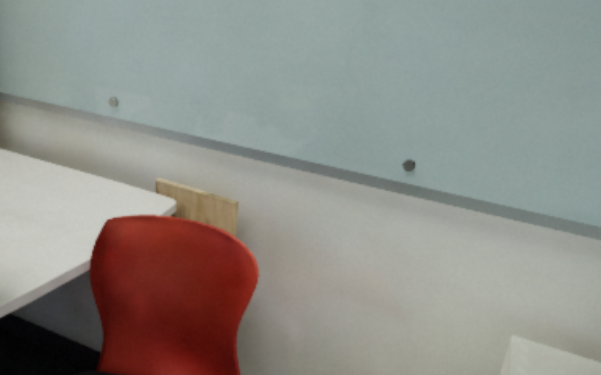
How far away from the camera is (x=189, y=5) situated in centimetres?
109.7

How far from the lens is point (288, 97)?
106.5 centimetres

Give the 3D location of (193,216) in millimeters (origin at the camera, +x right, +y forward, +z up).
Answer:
(-261, 1219, -71)

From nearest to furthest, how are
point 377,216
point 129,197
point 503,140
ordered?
point 503,140
point 377,216
point 129,197

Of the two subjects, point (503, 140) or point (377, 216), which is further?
point (377, 216)

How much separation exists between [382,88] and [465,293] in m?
0.469

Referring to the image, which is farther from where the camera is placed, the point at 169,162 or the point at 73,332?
the point at 73,332

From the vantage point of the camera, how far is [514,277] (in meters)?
1.010

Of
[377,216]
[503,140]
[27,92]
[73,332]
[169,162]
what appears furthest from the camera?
[73,332]

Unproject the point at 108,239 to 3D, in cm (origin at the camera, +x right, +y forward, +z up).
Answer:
(-36.1, 94.8, -9.7)

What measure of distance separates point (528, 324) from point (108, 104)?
43.47 inches

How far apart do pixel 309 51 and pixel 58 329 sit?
1.285 m

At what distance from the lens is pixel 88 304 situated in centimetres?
156.9

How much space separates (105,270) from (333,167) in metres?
0.503

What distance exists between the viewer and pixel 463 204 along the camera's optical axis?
99.5 cm

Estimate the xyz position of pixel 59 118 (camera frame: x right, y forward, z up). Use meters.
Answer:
(-0.670, 1.394, 0.193)

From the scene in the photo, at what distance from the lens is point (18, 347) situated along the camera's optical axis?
5.658 feet

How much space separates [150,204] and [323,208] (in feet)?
1.333

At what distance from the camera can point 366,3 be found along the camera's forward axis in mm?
945

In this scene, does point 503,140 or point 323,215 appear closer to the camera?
point 503,140

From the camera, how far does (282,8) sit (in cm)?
101.5

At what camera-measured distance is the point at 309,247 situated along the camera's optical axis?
46.68 inches

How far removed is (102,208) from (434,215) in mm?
730
